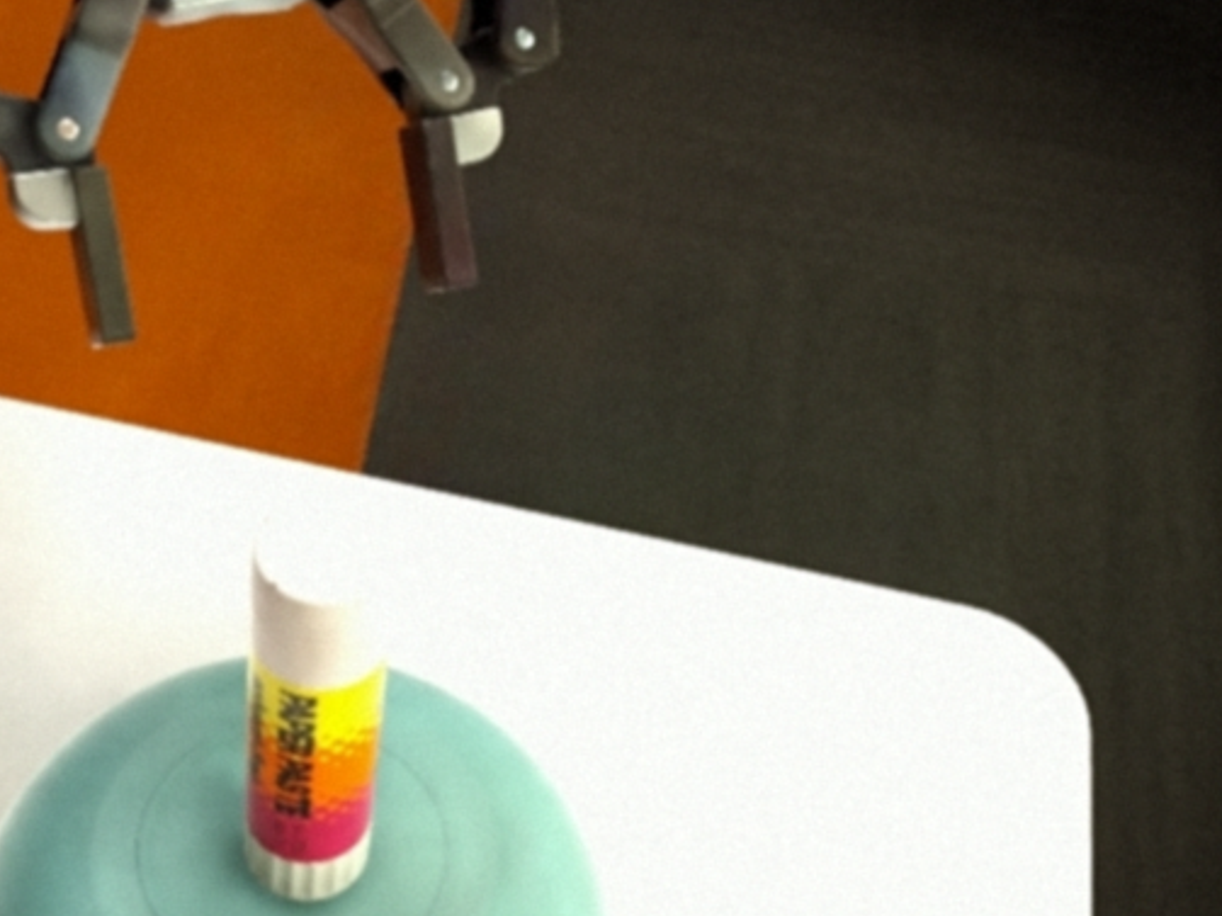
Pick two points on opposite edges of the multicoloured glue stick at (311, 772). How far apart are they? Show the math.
Real size ≈ 2.9 cm
Edges: (245, 771), (376, 774)
Size in the image = √((376 - 245)² + (774 - 771)²) = 131 px
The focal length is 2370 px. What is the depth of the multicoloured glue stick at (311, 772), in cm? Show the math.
Depth = focal length × real size / size in the image = 2370 × 2.9 / 131 = 52.5 cm
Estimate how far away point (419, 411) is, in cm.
159.8
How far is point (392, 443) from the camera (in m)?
1.577
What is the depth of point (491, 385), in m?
1.623
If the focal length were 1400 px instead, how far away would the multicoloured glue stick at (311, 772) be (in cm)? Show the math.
Depth = focal length × real size / size in the image = 1400 × 2.9 / 131 = 31.0 cm
